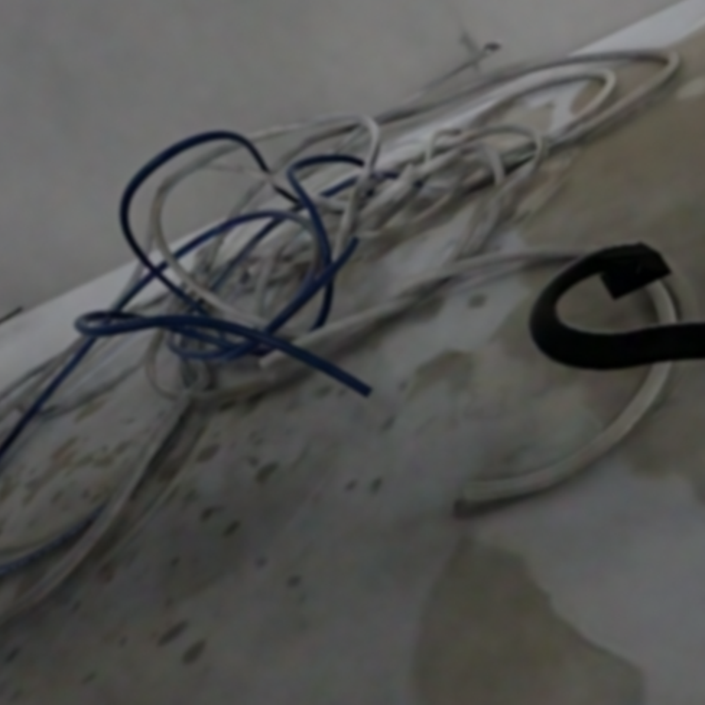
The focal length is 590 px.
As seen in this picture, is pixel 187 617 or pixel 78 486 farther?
pixel 78 486

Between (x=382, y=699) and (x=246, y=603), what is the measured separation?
0.237 feet

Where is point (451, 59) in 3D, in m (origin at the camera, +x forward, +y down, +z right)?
(0.524, -0.218, 0.088)

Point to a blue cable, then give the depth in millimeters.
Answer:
(22, 424), 439 millimeters

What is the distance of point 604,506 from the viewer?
0.151 m

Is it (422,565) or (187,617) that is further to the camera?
(187,617)

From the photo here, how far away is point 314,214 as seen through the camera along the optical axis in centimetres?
32.7

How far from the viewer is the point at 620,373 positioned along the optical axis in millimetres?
189

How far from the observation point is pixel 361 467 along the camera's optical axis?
22.6 cm

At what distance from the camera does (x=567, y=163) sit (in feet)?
1.127

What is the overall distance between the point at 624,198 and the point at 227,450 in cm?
21.8

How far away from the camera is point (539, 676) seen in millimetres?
122

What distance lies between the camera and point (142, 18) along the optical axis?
561 mm

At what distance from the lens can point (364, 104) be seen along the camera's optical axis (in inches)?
21.91

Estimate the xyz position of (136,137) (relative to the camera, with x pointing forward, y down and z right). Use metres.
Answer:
(0.614, -0.164, -0.164)

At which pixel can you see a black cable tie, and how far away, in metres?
(556,345), 0.117 metres

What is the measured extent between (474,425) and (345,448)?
57mm

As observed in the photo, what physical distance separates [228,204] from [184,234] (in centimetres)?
5.8

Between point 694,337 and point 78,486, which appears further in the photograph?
point 78,486
